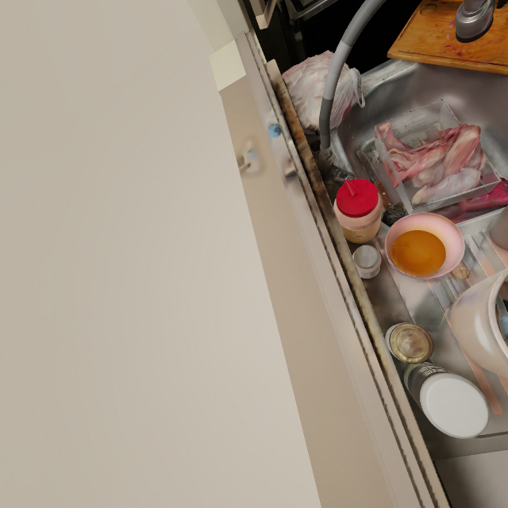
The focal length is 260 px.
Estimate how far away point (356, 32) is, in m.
0.342
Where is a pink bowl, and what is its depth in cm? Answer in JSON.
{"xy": [444, 246], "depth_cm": 48.5}
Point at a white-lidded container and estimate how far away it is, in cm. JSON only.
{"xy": [465, 417], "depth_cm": 27.4}
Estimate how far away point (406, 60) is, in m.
0.637
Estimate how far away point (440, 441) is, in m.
0.411
